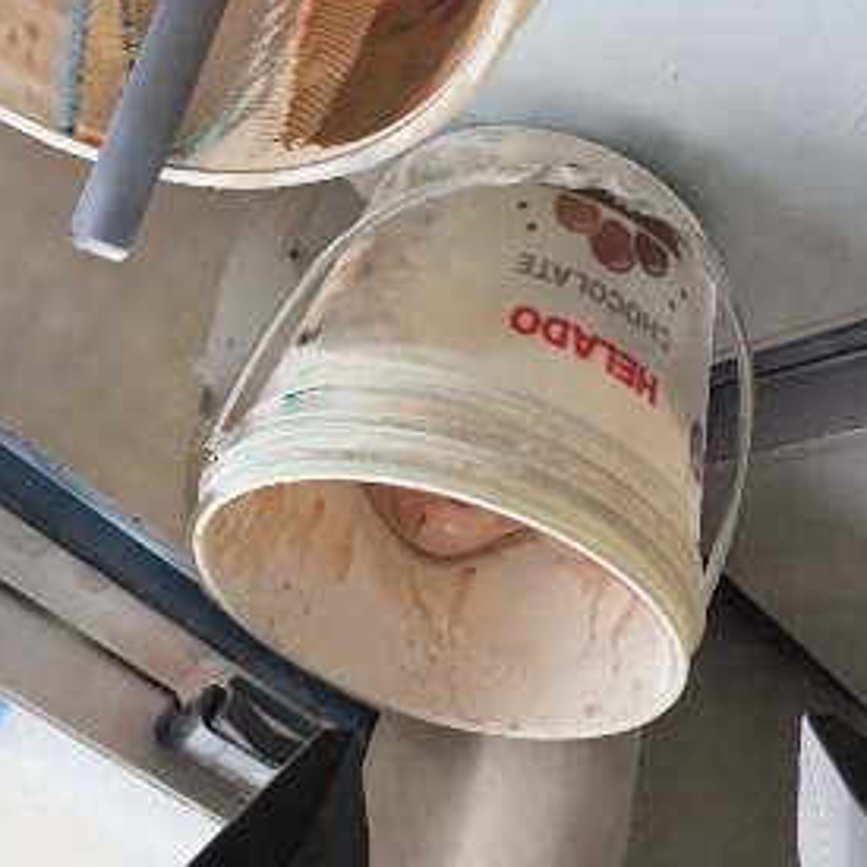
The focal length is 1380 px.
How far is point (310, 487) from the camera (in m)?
0.618
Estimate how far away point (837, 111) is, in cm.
53.8
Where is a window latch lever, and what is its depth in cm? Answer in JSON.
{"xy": [253, 714], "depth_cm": 55.5}
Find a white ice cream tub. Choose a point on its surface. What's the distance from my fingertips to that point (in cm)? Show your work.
Where the fingertips would meet: pixel (580, 783), depth ≈ 11.2 cm
White ice cream tub: pixel (546, 430), depth ≈ 47.6 cm
Forward = object depth - fingertip depth = 47.6 - 11.2 = 36.4 cm
Right of the fingertips ≈ 1.6 cm
Down from the fingertips ≈ 0.9 cm
Straight-line distance = √(forward² + right² + down²) = √(36.4² + 1.6² + 0.9²) = 36.4 cm
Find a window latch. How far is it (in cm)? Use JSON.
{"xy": [187, 739], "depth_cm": 54.2}
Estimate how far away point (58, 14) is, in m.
0.385
